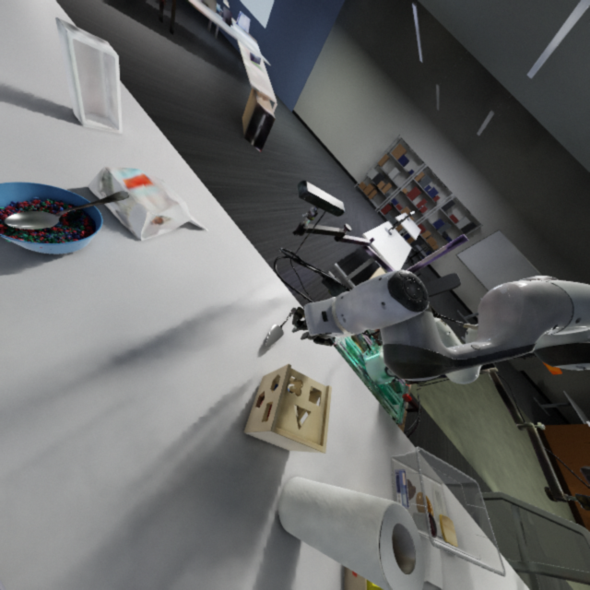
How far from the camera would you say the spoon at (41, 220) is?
41.7 cm.
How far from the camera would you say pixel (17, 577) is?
24.9 cm.
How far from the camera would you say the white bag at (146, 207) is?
55.1 cm.
